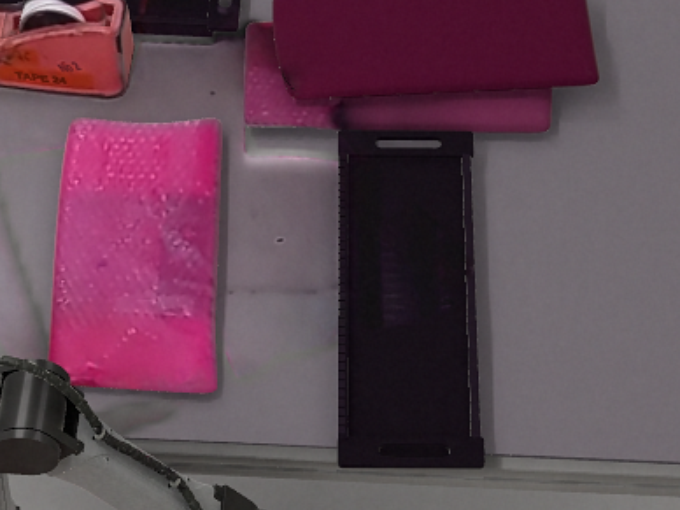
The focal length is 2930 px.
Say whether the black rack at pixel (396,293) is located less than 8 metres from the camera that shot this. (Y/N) Y.
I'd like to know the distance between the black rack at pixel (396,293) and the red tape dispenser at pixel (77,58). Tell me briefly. 0.48 metres or so.
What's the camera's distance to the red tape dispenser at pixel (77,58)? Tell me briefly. Close to 3.39 metres.
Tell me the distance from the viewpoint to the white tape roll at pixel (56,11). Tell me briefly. 3.36 metres or so.
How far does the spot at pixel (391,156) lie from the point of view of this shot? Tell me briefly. That's 3.34 metres.
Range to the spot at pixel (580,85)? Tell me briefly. 3.39 metres from the camera.
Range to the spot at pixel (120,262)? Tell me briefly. It's about 3.23 metres away.
